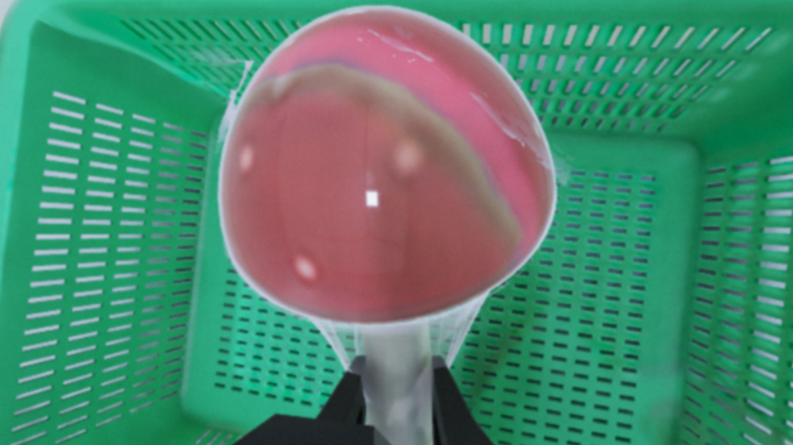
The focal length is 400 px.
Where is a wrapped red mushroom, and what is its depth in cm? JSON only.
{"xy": [399, 233], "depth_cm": 7.7}
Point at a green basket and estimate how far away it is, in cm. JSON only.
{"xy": [129, 23], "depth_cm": 17.1}
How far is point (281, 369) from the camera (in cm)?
24.5
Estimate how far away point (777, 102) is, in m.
0.158
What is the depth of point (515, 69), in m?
0.166
